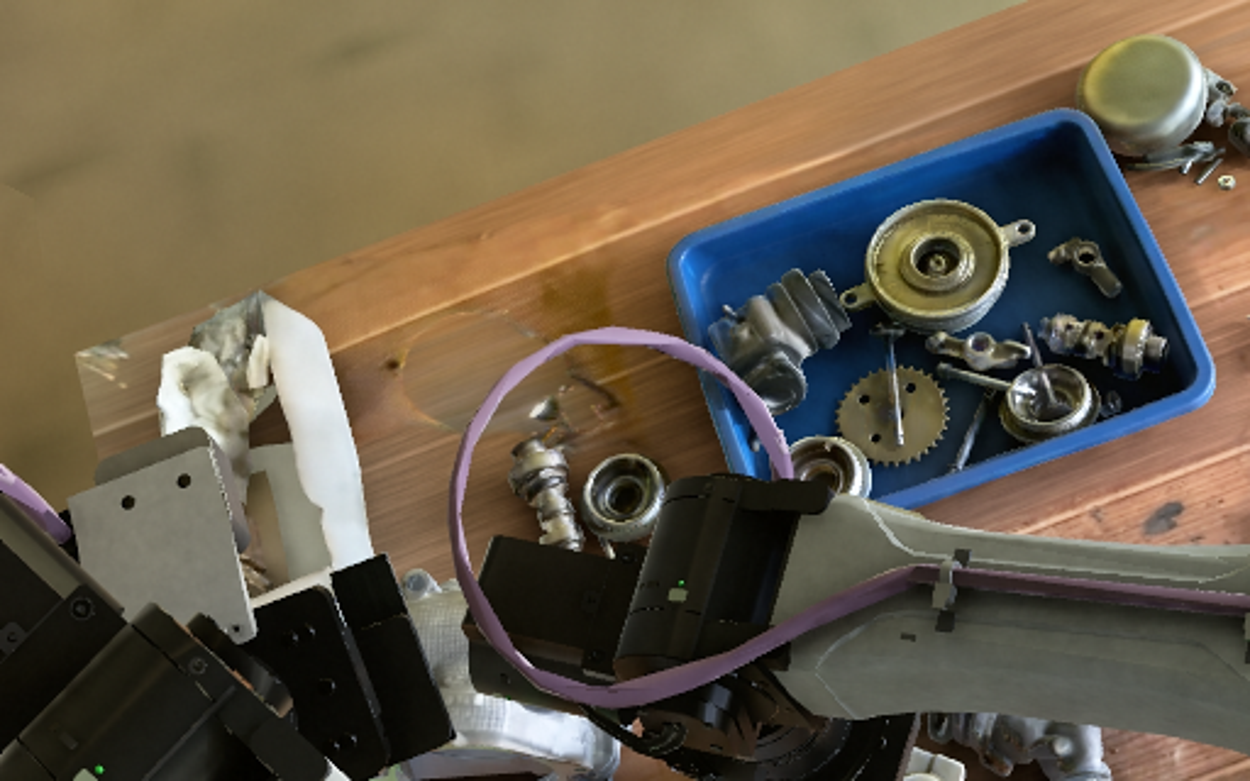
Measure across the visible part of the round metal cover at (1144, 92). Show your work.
True span ≈ 6.7 cm
Edges: (1107, 46), (1183, 139)
Span in the image = √((1183 - 1107)² + (139 - 46)²) = 120 px
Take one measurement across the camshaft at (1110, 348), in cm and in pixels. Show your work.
True span ≈ 6.0 cm
Edges: (1049, 344), (1169, 352)
Span in the image = √((1169 - 1049)² + (352 - 344)²) = 120 px
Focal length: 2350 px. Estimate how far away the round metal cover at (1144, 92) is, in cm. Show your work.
Distance from the camera = focal length · true span / span in the image = 2350 · 6.7 / 120 = 131.2 cm
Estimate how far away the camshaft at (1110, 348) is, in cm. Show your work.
Distance from the camera = focal length · true span / span in the image = 2350 · 6.0 / 120 = 117.5 cm
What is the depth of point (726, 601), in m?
0.762
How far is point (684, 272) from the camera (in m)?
1.246
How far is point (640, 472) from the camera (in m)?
1.218
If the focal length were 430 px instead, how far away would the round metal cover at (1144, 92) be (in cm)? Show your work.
Distance from the camera = focal length · true span / span in the image = 430 · 6.7 / 120 = 24.0 cm
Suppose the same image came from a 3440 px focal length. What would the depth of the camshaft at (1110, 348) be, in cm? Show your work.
Distance from the camera = focal length · true span / span in the image = 3440 · 6.0 / 120 = 172.0 cm
